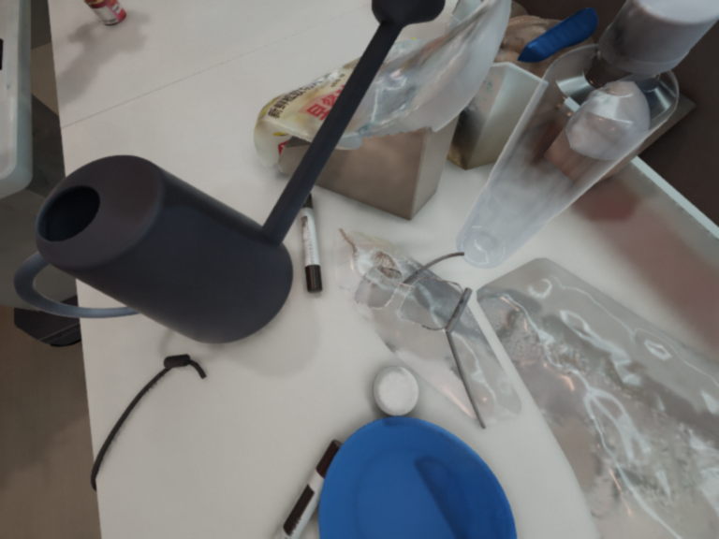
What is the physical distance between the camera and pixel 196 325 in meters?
0.243

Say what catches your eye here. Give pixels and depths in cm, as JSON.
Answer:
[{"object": "marker", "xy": [310, 250], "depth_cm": 31.8}, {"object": "watering can", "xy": [95, 218], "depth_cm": 16.3}, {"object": "spectacles", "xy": [435, 295], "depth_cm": 23.8}, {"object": "white cap", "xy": [390, 398], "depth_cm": 25.5}]

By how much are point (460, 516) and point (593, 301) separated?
239mm

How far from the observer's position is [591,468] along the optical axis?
0.234 m

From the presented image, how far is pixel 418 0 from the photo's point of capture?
15.6 cm

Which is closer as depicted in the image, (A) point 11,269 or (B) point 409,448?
(B) point 409,448

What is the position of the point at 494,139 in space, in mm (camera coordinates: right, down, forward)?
(159, -152, 319)

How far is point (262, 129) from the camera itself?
319 mm

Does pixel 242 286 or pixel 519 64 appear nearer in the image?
pixel 242 286

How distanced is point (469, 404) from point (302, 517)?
0.583ft

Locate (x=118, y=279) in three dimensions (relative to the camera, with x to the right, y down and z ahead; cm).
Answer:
(-15.1, 0.6, 17.0)

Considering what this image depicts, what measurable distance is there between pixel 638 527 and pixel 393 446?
0.642ft

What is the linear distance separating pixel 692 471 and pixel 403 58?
0.438 m

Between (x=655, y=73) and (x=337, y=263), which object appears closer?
(x=655, y=73)

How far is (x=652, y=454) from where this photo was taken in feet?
0.740

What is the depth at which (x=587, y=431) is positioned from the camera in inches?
9.34

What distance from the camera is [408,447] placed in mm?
255

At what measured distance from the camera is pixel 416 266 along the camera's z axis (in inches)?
12.52
